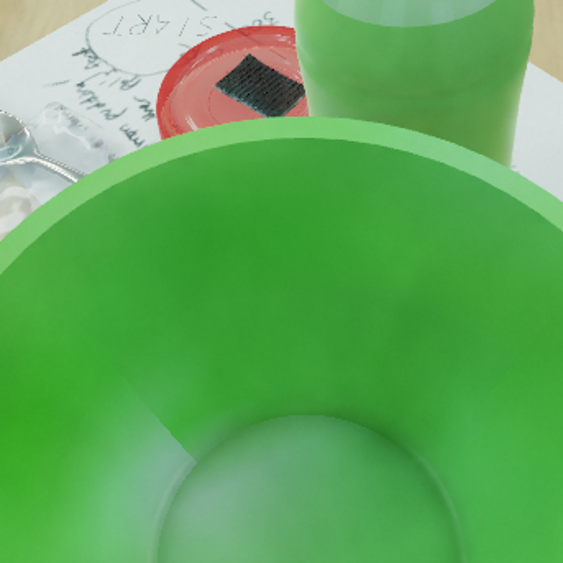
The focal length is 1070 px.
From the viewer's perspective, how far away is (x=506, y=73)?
29.0 cm

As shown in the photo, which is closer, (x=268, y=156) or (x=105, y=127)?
(x=268, y=156)

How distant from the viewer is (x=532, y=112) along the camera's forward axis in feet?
1.562

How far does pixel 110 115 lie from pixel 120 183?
11.95 inches

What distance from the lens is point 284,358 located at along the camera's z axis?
0.852 ft

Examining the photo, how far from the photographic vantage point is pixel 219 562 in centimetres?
25.4

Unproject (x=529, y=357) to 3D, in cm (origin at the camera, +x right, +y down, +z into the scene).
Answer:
(5.3, 1.6, 22.8)

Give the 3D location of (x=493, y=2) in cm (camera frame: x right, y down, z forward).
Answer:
(5.5, -7.2, 27.3)

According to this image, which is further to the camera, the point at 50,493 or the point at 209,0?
the point at 209,0

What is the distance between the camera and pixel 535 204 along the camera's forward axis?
0.673ft

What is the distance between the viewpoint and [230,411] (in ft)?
0.865

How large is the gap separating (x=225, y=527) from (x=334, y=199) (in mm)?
86

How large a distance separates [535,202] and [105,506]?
118 millimetres

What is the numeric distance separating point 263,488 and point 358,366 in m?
0.038

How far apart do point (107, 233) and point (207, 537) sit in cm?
8.3

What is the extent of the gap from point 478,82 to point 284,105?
0.199 meters

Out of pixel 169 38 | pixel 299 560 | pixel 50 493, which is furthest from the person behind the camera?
pixel 169 38

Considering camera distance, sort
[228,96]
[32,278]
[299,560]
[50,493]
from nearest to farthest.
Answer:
[32,278]
[50,493]
[299,560]
[228,96]

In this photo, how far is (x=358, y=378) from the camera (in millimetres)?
260

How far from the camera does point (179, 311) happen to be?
0.797 ft

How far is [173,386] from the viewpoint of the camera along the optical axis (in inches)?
9.97

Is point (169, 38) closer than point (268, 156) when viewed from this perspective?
No

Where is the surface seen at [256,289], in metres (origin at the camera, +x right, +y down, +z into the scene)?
(-0.006, 0.002, 0.246)
